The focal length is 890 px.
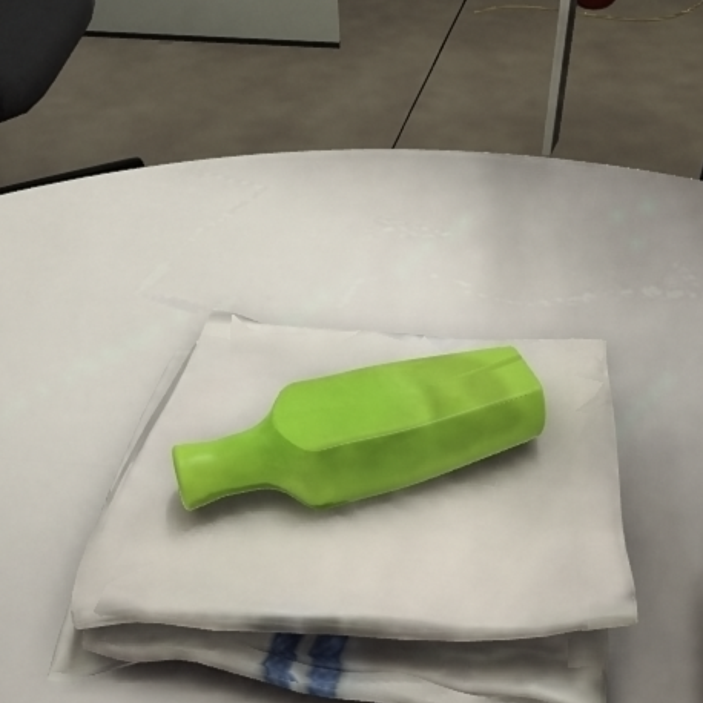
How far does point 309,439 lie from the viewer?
274mm

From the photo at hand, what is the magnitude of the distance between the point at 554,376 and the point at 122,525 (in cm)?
15.9

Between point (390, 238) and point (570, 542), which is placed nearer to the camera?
point (570, 542)

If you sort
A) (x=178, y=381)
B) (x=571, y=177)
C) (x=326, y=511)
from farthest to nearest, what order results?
(x=571, y=177), (x=178, y=381), (x=326, y=511)

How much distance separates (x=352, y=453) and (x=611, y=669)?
0.333 ft

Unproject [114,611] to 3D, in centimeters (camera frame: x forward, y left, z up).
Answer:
(26.3, 6.9, -7.6)

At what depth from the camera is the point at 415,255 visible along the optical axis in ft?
1.36

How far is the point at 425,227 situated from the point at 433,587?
0.21 metres

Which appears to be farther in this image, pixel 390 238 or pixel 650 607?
pixel 390 238

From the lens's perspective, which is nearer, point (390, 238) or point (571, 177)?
point (390, 238)

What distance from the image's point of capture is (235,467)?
0.28 metres

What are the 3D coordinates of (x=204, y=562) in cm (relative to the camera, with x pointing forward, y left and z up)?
(27.3, 4.5, -6.4)

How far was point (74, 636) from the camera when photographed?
0.916 feet

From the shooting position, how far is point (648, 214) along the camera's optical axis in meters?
0.43

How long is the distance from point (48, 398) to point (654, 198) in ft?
0.99

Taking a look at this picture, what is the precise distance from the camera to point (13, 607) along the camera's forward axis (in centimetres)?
29.0

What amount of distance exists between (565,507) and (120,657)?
5.65 inches

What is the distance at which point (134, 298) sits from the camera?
1.311 ft

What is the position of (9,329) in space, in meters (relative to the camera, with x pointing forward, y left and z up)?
(0.388, 0.147, 0.010)

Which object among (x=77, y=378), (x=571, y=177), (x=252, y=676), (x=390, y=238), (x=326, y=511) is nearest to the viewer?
(x=252, y=676)

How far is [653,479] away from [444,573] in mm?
98

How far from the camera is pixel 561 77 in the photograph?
0.46 meters

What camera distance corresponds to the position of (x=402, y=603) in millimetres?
252
